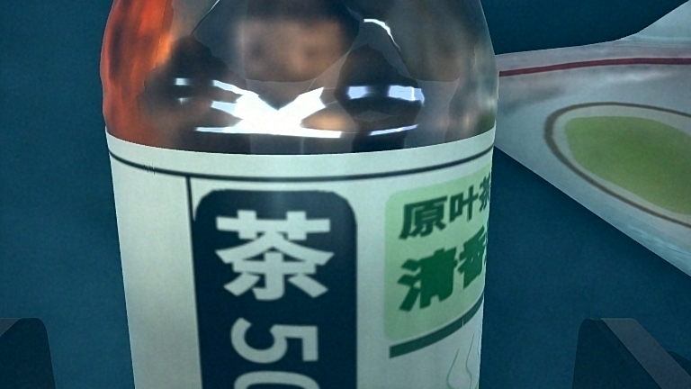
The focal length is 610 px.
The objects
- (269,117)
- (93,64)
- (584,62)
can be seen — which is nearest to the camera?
(269,117)

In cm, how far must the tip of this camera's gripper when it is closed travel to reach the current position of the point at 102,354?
7.9

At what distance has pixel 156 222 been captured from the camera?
3.32 inches

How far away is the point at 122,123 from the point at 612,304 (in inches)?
5.00

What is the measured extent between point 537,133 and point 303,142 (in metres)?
0.072

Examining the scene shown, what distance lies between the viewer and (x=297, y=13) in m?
0.073

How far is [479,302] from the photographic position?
0.101 m

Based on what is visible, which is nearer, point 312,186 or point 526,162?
point 312,186

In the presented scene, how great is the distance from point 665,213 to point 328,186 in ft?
0.264

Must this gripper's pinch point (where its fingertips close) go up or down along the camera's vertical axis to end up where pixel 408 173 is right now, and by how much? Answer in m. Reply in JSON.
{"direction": "up", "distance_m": 0.030}

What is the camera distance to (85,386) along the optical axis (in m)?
0.159

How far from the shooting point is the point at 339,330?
0.083 m

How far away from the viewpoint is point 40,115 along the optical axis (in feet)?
0.456

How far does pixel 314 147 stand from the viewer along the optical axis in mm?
75

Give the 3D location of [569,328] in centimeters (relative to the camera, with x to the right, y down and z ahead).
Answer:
(5.8, 3.4, 15.6)

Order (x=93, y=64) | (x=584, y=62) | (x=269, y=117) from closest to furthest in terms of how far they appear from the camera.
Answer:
1. (x=269, y=117)
2. (x=584, y=62)
3. (x=93, y=64)

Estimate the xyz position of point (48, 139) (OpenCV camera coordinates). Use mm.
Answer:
(-69, -13, 141)

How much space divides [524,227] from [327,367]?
0.266 ft

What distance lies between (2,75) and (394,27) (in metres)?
0.103

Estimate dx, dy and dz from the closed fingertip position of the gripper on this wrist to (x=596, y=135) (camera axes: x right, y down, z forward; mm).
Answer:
(57, -39, 20)

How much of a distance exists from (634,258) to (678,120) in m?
0.053

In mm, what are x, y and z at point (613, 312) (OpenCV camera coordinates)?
(68, 30, 155)

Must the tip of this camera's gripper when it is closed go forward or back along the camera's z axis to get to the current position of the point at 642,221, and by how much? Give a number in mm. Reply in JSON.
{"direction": "forward", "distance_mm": 22}

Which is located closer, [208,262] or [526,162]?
[208,262]

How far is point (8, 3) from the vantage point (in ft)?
0.434

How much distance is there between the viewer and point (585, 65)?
10.9 cm

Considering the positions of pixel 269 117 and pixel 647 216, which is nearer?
pixel 269 117
